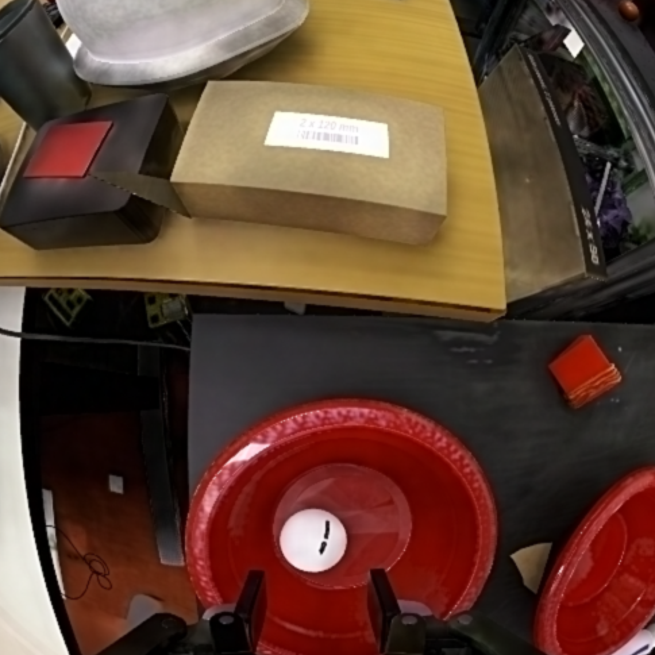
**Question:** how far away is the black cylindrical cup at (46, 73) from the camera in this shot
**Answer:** Approx. 17.4 centimeters.

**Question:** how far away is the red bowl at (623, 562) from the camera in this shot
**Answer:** Approx. 20.4 centimeters.

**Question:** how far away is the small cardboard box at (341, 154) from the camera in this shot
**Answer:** Approx. 18.4 centimeters.

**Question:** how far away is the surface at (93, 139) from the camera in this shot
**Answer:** Approx. 17.8 centimeters.

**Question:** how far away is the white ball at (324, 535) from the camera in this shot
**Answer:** Approx. 17.7 centimeters.

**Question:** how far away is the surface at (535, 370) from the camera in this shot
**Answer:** Approx. 23.7 centimeters.

